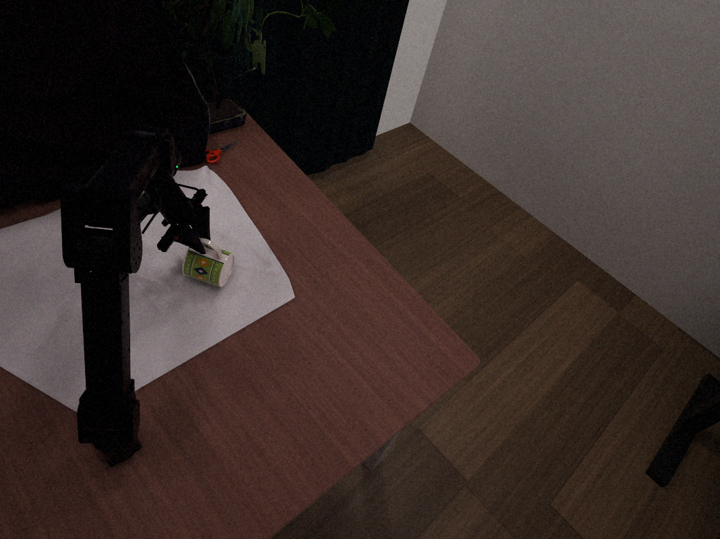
depth at pixel column 623, row 452 (m)	1.81
depth at pixel column 202, row 236 (m)	1.00
depth at the coffee cup located at column 215, row 274 (m)	1.01
depth at pixel column 515, row 88 (m)	2.37
depth at pixel column 671, row 127 (m)	1.94
depth at pixel column 498, row 48 (m)	2.34
